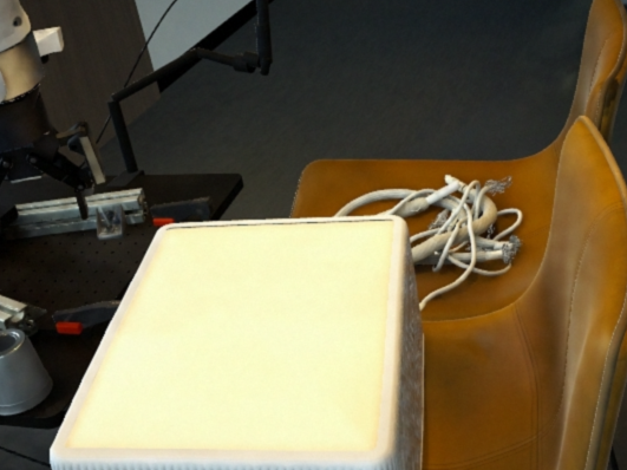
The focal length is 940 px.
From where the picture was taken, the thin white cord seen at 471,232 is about 1.2 meters away.
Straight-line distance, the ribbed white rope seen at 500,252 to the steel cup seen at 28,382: 0.6 meters.
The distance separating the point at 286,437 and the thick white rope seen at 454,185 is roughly 0.7 meters.
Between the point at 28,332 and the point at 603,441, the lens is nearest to the point at 603,441.
